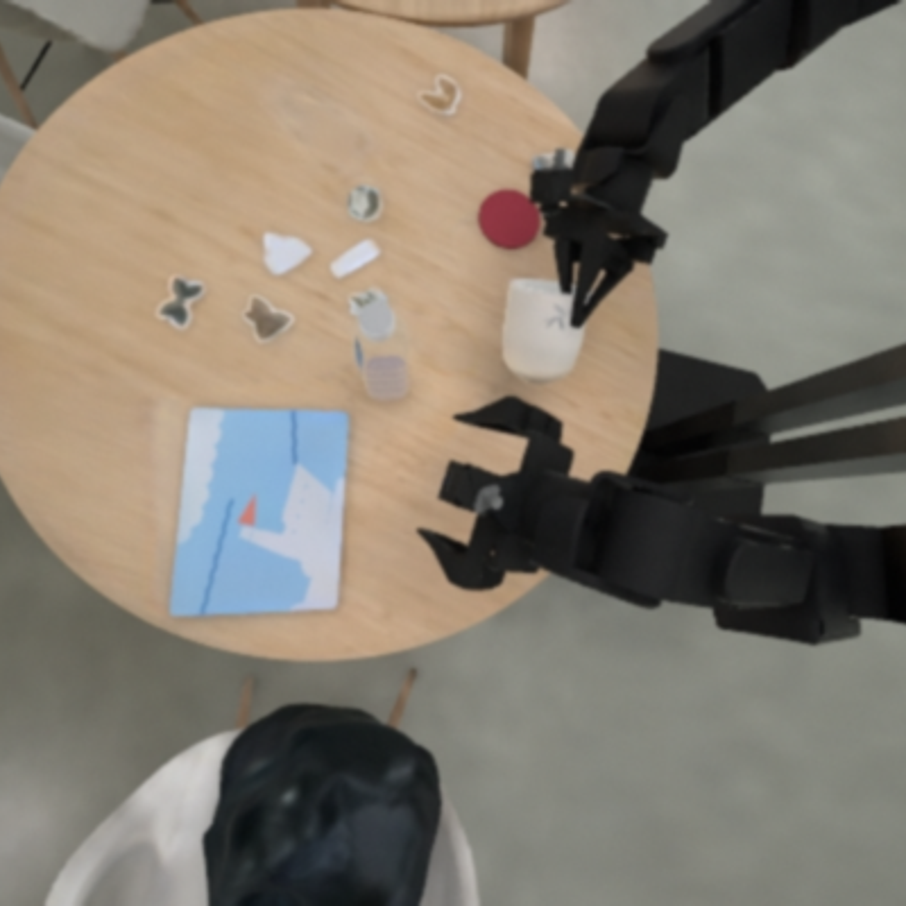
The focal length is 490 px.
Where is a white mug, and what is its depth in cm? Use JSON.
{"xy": [537, 306], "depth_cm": 47.8}
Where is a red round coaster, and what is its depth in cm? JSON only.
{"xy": [508, 225], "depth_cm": 69.9}
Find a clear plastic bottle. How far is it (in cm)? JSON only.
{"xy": [383, 365], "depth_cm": 49.5}
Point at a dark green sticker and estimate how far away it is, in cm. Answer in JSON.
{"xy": [182, 291], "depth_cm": 64.2}
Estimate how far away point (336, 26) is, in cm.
71.6
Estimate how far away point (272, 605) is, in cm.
60.2
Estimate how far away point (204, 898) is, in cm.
82.8
